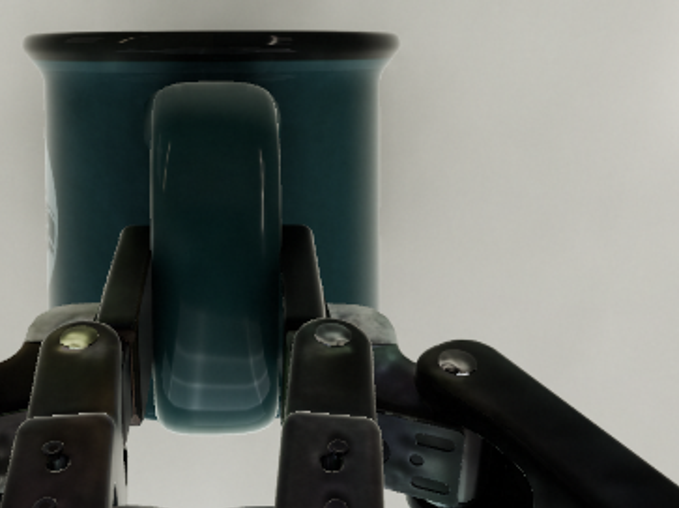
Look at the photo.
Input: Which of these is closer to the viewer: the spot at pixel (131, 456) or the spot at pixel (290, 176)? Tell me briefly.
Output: Should be the spot at pixel (290, 176).
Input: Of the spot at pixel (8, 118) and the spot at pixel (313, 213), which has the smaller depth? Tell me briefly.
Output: The spot at pixel (313, 213) is closest.
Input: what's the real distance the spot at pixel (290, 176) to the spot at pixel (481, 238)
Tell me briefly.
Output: Roughly 4.8 inches in a straight line.
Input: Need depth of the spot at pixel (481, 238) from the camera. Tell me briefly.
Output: 11.5 inches.
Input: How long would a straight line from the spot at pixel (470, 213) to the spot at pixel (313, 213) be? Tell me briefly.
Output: About 4.3 inches.
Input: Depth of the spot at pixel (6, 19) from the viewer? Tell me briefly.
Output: Maybe 10.2 inches.
